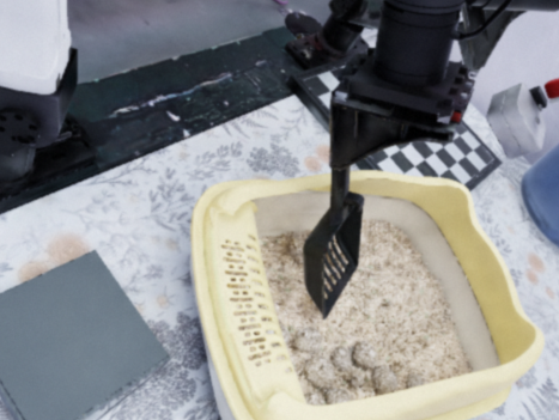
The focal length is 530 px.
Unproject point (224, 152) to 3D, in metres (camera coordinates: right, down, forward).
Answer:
(-0.073, -0.076, 0.701)

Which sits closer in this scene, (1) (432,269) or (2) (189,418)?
(2) (189,418)

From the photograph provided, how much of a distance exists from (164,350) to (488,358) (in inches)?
14.72

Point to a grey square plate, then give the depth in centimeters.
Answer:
(61, 339), 46.0 centimeters

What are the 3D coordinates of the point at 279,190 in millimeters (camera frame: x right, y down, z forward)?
(0, -20, 547)

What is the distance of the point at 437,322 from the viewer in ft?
2.17

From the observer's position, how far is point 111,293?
0.50m

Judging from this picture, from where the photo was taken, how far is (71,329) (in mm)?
468

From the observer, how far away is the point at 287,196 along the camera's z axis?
0.61 meters

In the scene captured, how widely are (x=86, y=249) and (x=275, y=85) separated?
42.4 centimetres

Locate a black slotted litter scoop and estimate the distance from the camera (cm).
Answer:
(348,224), 60.9 cm

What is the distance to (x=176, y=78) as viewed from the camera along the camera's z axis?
73.8 centimetres

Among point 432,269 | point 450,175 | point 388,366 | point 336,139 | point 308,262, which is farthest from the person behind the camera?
point 450,175

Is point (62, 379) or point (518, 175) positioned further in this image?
point (518, 175)

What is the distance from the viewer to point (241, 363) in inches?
17.25

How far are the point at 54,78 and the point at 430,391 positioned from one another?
1.338ft

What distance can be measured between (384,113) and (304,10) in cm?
67.6

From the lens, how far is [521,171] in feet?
3.43

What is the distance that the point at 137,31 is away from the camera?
75.8cm
